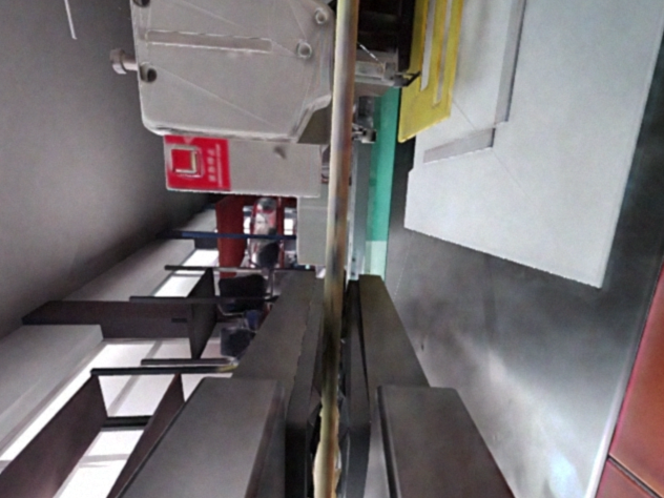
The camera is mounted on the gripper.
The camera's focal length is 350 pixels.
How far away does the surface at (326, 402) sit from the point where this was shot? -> 5.1 centimetres.
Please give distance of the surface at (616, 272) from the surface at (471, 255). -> 13.0 centimetres.
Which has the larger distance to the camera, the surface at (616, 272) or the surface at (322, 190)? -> The surface at (322, 190).
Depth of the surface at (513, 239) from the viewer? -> 22.4 centimetres.
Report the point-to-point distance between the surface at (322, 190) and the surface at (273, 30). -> 54.0 centimetres.
